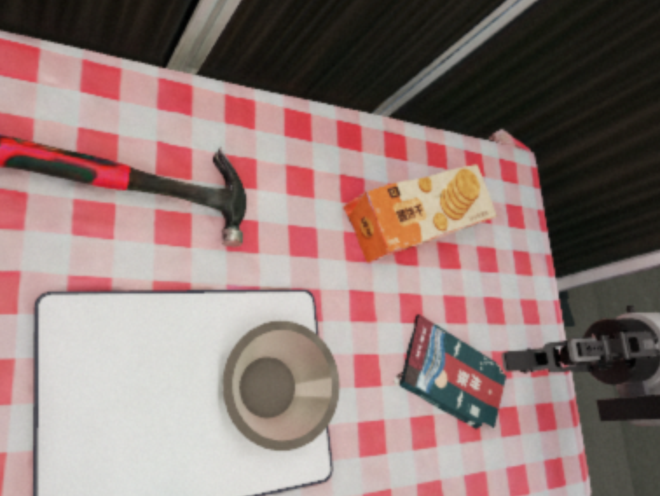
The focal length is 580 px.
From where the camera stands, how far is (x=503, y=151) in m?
0.99

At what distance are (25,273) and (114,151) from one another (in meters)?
0.16

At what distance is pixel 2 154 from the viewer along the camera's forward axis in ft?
1.88

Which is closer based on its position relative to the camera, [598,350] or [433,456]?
[598,350]

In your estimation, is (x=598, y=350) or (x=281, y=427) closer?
(x=598, y=350)

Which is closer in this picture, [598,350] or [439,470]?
[598,350]

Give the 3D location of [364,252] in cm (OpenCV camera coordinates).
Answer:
(4.8, 0.6, 78.1)

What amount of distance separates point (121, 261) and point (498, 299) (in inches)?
21.74

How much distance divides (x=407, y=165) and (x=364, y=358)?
307mm

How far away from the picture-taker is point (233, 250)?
27.14 inches

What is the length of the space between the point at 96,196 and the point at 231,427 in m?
0.28

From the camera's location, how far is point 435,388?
768 mm

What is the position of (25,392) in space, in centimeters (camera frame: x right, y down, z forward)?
(-27.9, 13.3, 54.8)

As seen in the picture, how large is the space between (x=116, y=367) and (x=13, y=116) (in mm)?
276

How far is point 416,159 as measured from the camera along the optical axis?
88.0cm

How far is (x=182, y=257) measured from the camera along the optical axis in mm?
654

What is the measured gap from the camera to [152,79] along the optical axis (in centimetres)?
69.7

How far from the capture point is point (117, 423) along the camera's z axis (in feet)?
1.88

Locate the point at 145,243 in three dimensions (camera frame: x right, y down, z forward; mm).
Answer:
(-198, -4, 640)

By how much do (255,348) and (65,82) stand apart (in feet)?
1.16

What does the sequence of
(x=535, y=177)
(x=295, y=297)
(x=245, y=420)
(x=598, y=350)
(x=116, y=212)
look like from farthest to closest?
1. (x=535, y=177)
2. (x=295, y=297)
3. (x=116, y=212)
4. (x=245, y=420)
5. (x=598, y=350)

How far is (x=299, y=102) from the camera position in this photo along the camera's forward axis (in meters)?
0.80

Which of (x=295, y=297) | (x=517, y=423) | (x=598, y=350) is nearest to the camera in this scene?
(x=598, y=350)
